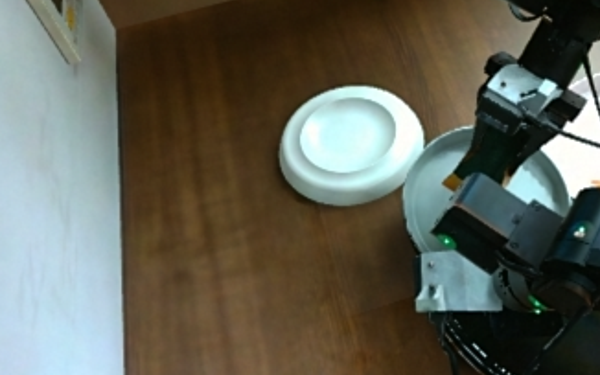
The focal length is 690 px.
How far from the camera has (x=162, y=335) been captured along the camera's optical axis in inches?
30.49

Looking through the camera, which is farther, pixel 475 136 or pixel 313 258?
pixel 313 258

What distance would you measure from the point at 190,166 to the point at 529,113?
0.472 meters

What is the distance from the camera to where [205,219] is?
853 millimetres

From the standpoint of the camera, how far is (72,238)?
2.374 feet

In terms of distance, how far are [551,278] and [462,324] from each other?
25.5 centimetres

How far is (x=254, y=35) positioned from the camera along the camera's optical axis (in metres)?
1.033

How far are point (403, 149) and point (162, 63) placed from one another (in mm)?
411

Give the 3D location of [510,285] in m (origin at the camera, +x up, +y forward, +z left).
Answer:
(-0.081, 0.553, -0.174)

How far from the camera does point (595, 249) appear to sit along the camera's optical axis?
0.430 m

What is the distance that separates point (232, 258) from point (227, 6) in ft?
1.501

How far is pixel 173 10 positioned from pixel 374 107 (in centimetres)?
40.3

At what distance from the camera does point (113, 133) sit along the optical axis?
0.949 metres

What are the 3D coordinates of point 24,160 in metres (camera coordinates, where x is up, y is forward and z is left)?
(0.026, 0.664, 0.245)

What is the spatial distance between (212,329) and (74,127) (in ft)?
0.904

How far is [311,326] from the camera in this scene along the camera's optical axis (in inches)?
29.17

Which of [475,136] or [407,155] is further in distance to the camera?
[407,155]

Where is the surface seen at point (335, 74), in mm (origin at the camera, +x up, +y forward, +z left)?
(158, 952, -52)

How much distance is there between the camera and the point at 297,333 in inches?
29.13

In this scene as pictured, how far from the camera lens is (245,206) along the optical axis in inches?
33.51
